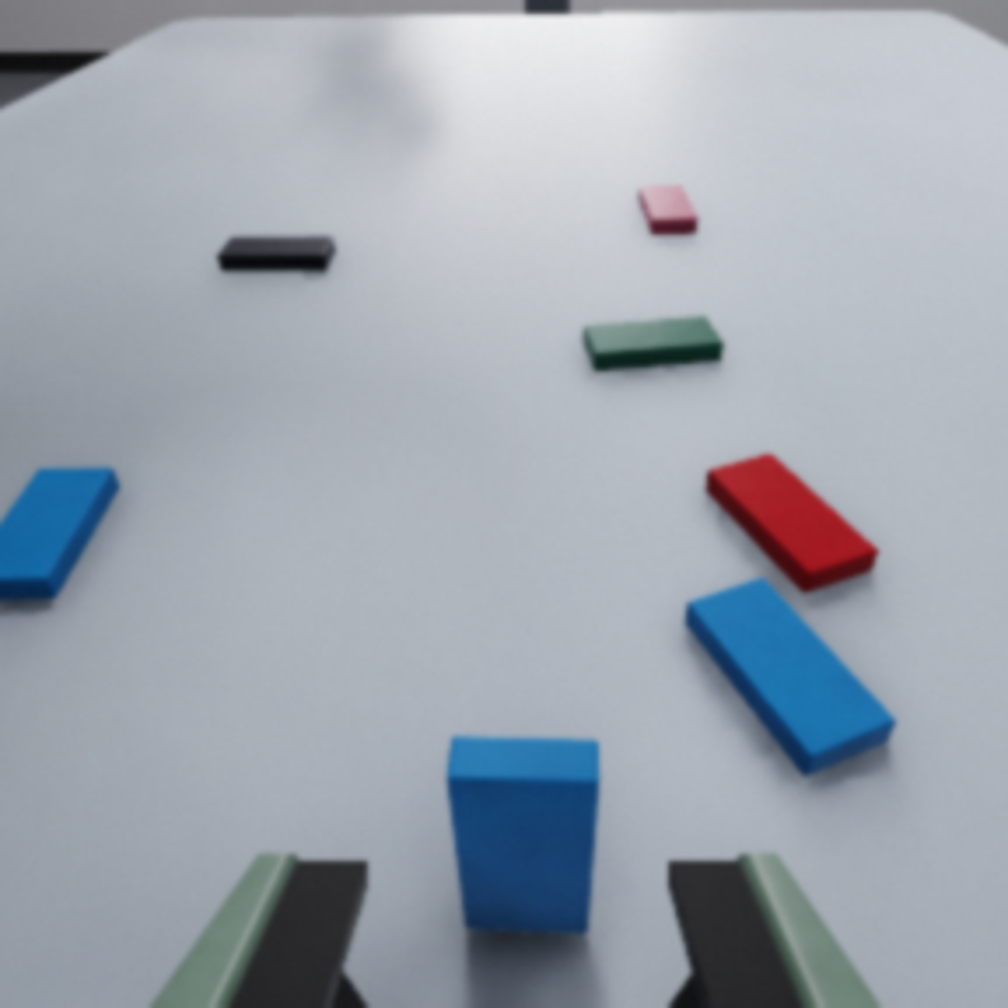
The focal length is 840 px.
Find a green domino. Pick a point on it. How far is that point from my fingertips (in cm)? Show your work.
Where the fingertips would meet: at (517, 952), depth ≈ 9.2 cm
Green domino: at (698, 344), depth ≈ 28.0 cm
Forward = object depth - fingertip depth = 28.0 - 9.2 = 18.8 cm
Right of the fingertips ≈ 5.8 cm
Down from the fingertips ≈ -10.2 cm
Straight-line distance = √(forward² + right² + down²) = √(18.8² + 5.8² + (-10.2)²) = 22.2 cm
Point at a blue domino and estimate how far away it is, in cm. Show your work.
Location: (796, 659)
Opposite edges: (724, 588), (854, 755)
Span in pixels = √((854 - 724)² + (755 - 588)²) = 212 px
Physical span ≈ 4.5 cm
Depth = focal length × physical span / span in pixels = 840 × 4.5 / 212 = 17.8 cm
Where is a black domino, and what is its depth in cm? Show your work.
Location: (239, 250)
Opposite edges: (217, 253), (335, 253)
Span in pixels = 335 - 217 = 118 px
Physical span ≈ 4.8 cm
Depth = focal length × physical span / span in pixels = 840 × 4.8 / 118 = 34.2 cm
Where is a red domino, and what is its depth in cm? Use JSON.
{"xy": [782, 533], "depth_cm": 20.6}
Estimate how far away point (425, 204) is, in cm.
40.6
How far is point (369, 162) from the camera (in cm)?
45.7
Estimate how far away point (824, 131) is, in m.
0.492
